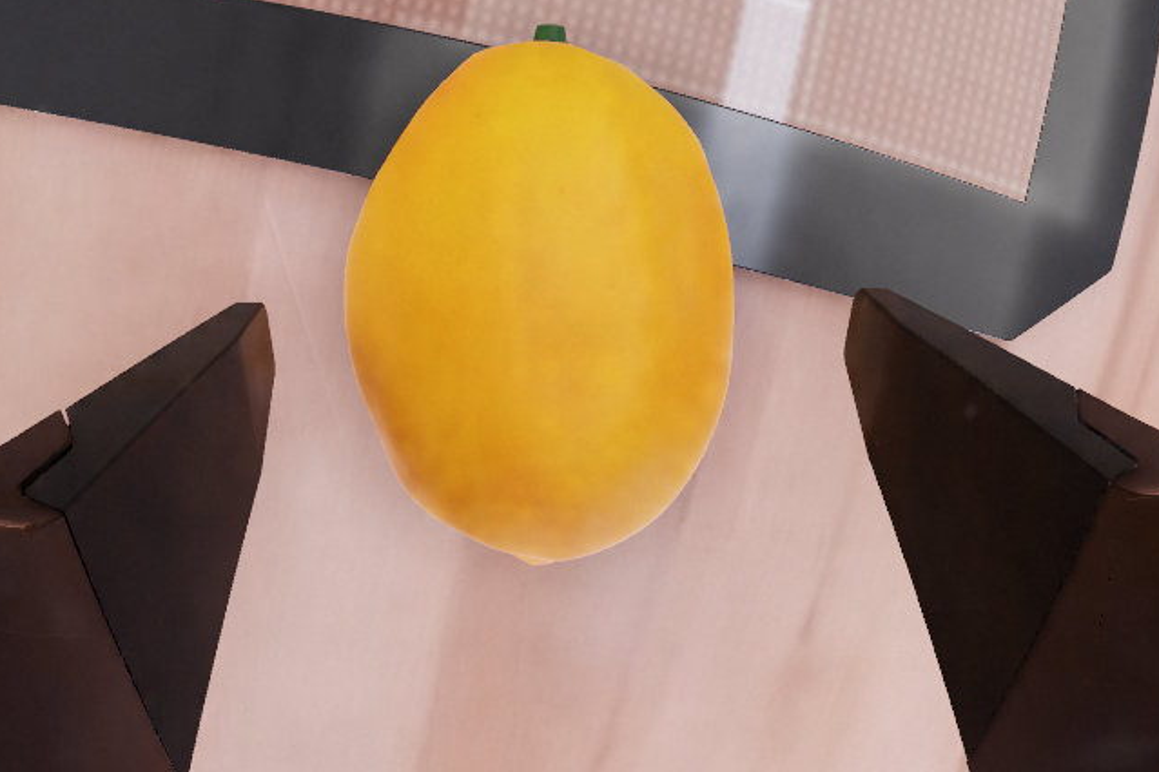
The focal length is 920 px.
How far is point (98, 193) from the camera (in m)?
0.144
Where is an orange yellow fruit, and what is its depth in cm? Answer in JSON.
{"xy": [505, 258], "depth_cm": 9.6}
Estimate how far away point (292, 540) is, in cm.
15.6
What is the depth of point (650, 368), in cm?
9.9
